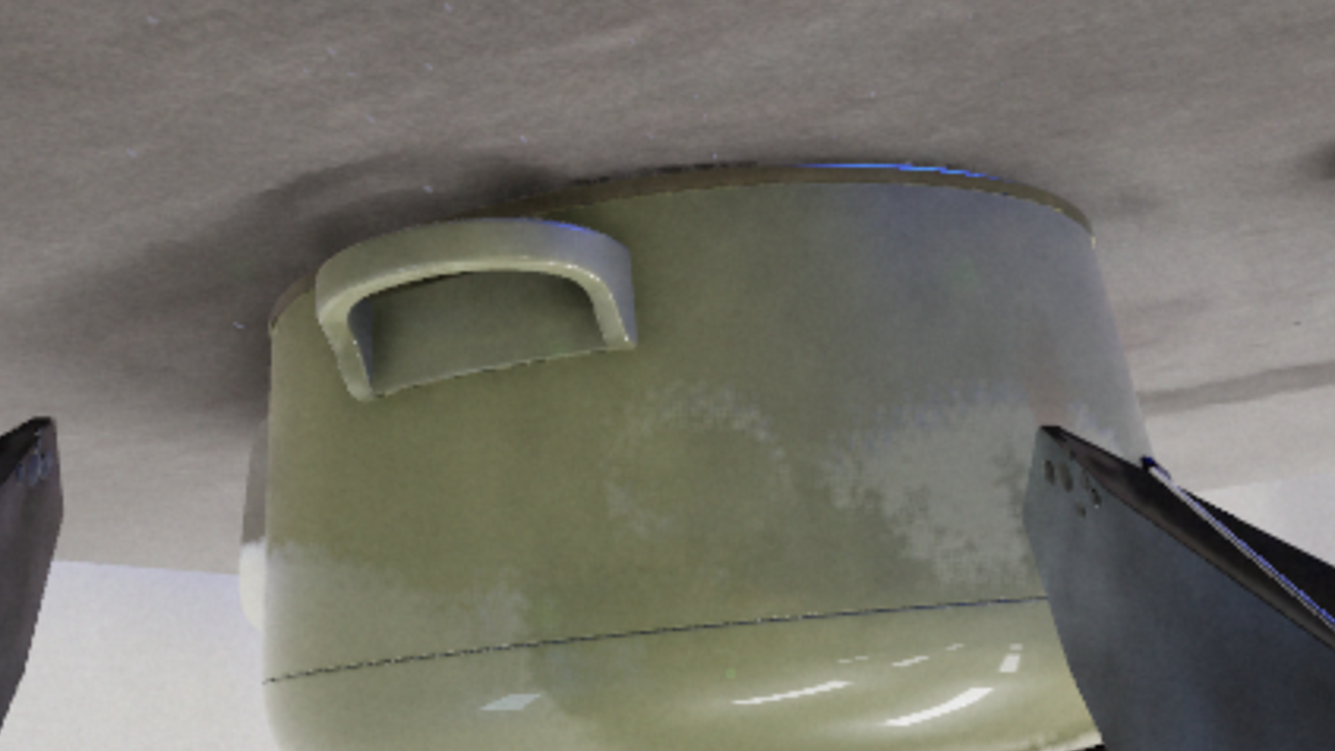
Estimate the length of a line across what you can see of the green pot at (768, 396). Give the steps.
Physical span ≈ 23.0 cm
Edge pixels: (243, 514), (1154, 456)
Span in the image = sqrt((1154 - 243)^2 + (514 - 456)^2) = 913 px
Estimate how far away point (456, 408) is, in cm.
34.6
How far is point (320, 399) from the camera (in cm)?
38.0
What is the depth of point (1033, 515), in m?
0.14
